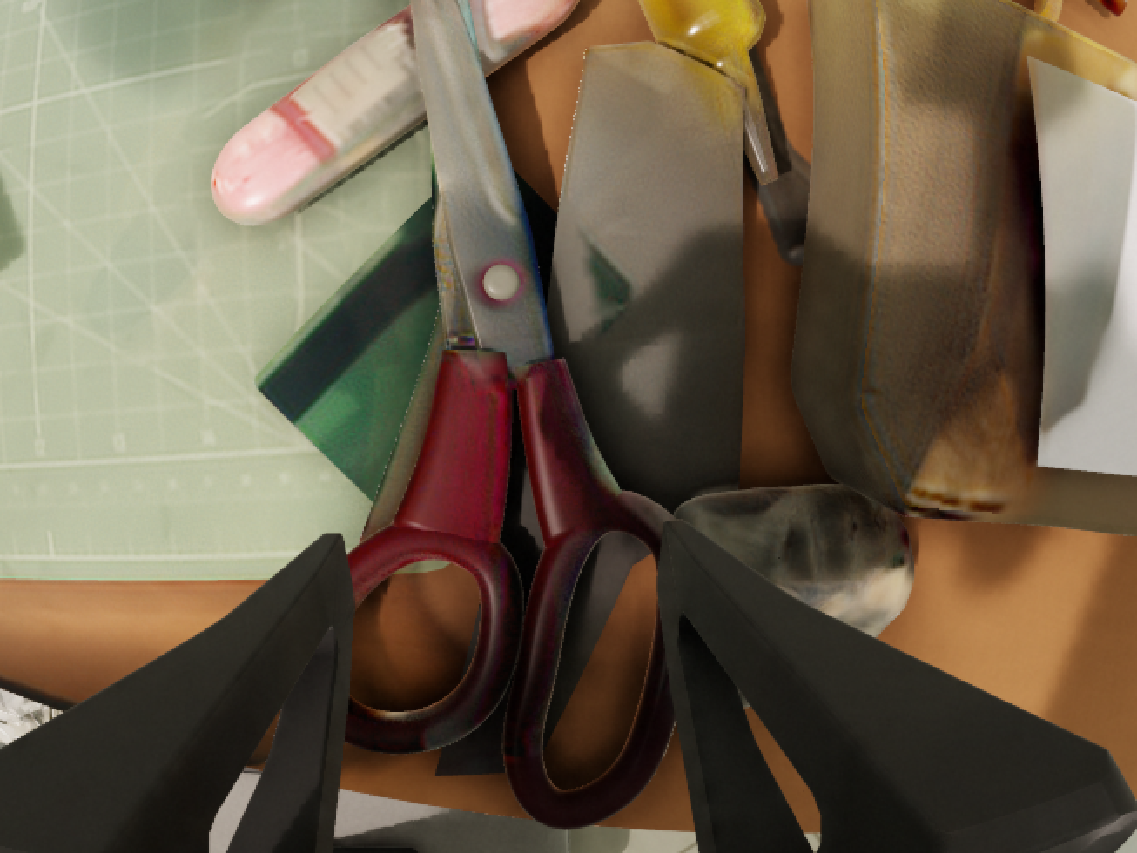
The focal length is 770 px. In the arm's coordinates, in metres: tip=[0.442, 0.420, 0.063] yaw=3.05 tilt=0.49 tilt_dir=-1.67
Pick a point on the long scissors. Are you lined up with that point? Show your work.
Long scissors: at (486, 361)
Going straight down, the gripper lands at: (500, 501)
Error right in the picture ≈ -0.002 m
Error up in the picture ≈ 0.032 m
Picture right, in the arm's axes = (cos(yaw), sin(yaw)) = (cos(3.05), sin(3.05)) = (-0.996, 0.091)
Picture up, in the arm's axes = (-sin(yaw), cos(yaw)) = (-0.091, -0.996)
Move = error right × picture right + error up × picture up = -0.002 × (-0.996, 0.091) + 0.032 × (-0.091, -0.996) = (-0.001, -0.032) m
New position = tip + move = (0.442, 0.420) + (-0.001, -0.032) = (0.441, 0.388) m
Length of the move = √((-0.001)² + (-0.032)²) = 0.032 m
Lined up (within 0.02 m)? 0.032 ≥ 0.02, so no
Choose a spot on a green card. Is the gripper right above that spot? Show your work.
Green card: at (363, 401)
Going straight down, the gripper lands at: (500, 501)
Error right in the picture ≈ -0.031 m
Error up in the picture ≈ 0.024 m
Picture right, in the arm's axes = (cos(yaw), sin(yaw)) = (cos(3.05), sin(3.05)) = (-0.996, 0.091)
Picture up, in the arm's axes = (-sin(yaw), cos(yaw)) = (-0.091, -0.996)
Move = error right × picture right + error up × picture up = -0.031 × (-0.996, 0.091) + 0.024 × (-0.091, -0.996) = (0.029, -0.027) m
New position = tip + move = (0.442, 0.420) + (0.029, -0.027) = (0.471, 0.393) m
Length of the move = √(0.029² + (-0.027)²) = 0.040 m
Lined up (within 0.02 m)? 0.040 ≥ 0.02, so no
